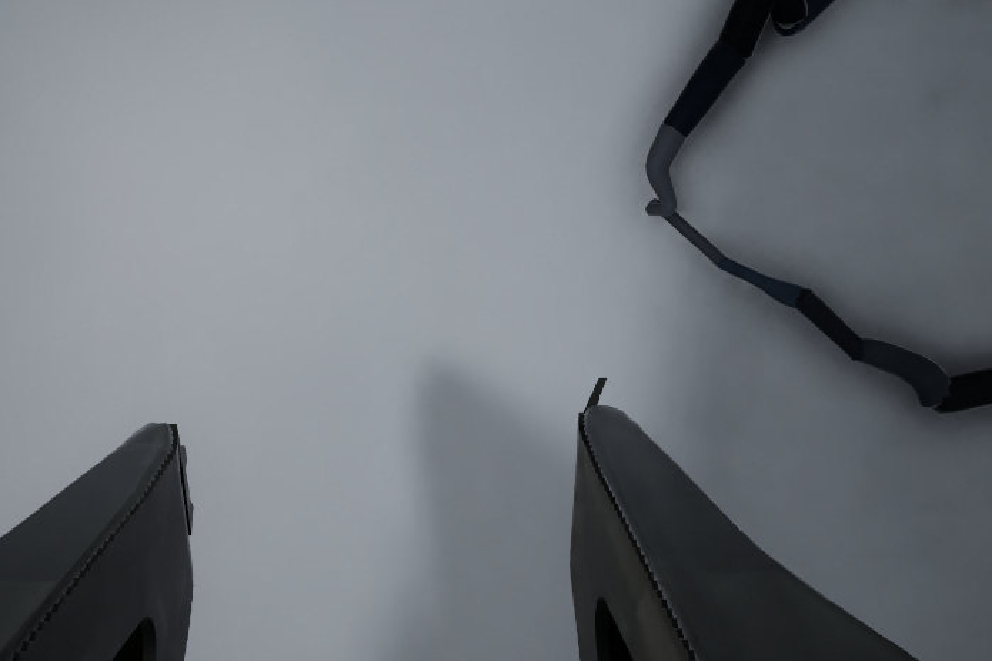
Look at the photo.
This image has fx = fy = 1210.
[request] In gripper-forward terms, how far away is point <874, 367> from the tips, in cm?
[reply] 6.9
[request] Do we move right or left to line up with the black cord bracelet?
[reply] right
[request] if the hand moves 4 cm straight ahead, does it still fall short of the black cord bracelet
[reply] Yes
